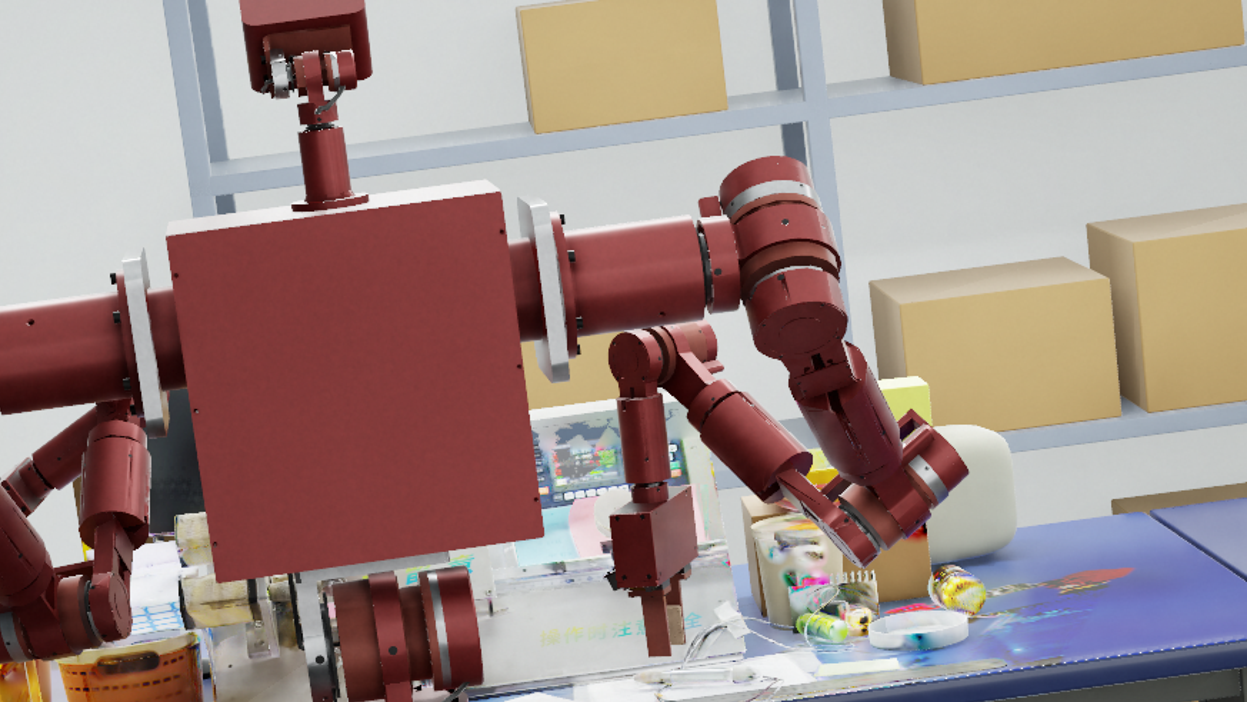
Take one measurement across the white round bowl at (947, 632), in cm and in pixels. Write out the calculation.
Physical span ≈ 10.1 cm
Edge pixels: (868, 635), (966, 626)
Apparent span = √((966 - 868)² + (635 - 626)²) = 98 px
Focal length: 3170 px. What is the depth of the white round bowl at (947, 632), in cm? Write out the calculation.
Distance from the camera = focal length · physical span / apparent span = 3170 · 10.1 / 98 = 326.7 cm
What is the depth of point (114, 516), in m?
3.001
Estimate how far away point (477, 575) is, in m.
3.301
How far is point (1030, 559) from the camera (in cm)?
361.1
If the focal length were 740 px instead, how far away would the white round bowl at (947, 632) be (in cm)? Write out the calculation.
Distance from the camera = focal length · physical span / apparent span = 740 · 10.1 / 98 = 76.3 cm
